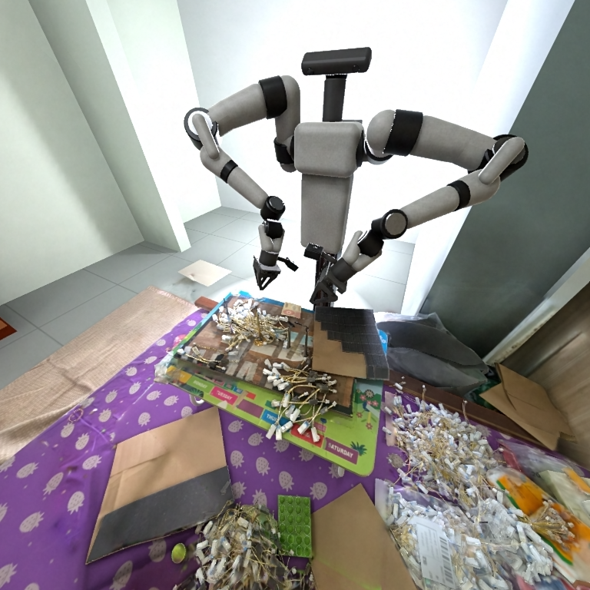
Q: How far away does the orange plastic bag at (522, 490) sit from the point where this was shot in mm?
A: 556 millimetres
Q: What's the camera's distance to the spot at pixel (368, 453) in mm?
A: 450 millimetres
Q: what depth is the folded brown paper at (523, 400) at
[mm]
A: 820 millimetres
